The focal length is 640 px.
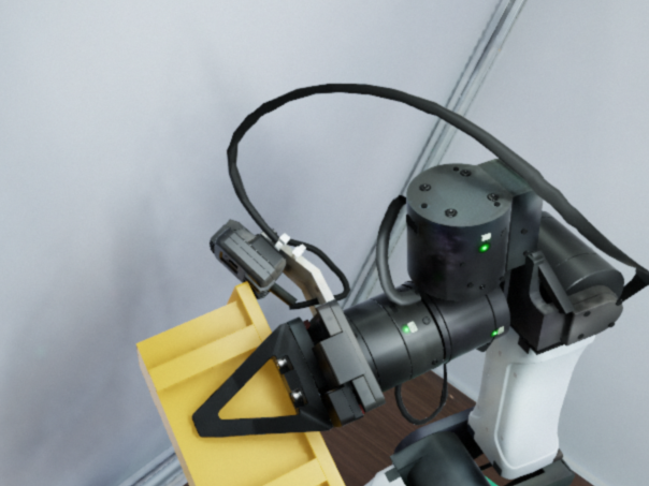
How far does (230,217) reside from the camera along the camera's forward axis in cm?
67.6

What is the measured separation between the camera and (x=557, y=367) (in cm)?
48.5

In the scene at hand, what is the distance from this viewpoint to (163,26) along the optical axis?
16.73 inches

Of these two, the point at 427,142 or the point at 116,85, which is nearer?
the point at 116,85

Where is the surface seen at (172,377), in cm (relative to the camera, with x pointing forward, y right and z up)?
(37.8, -9.2, -8.1)

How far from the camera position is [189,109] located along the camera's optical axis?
0.50 meters

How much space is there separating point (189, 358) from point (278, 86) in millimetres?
316

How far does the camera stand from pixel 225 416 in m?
0.39

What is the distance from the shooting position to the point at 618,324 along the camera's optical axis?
3.708ft

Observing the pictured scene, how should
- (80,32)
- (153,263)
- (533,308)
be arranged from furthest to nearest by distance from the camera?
(153,263) > (533,308) > (80,32)

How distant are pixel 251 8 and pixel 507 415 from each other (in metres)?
0.38

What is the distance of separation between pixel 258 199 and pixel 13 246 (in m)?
0.33

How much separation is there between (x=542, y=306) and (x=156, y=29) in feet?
1.00

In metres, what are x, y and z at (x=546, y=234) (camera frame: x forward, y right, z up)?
(0.438, 0.142, 0.006)

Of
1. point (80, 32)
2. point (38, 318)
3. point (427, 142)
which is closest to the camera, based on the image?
point (80, 32)

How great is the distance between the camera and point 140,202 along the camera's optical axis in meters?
0.52

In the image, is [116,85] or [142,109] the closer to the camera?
[116,85]

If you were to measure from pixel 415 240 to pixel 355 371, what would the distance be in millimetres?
82

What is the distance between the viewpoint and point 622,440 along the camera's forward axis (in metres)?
1.18

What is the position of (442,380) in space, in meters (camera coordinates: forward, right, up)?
(1.260, 0.221, -0.263)

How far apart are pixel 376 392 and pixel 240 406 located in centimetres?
8.9

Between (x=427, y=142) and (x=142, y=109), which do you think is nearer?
(x=142, y=109)

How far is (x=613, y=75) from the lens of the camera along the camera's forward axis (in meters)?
1.04
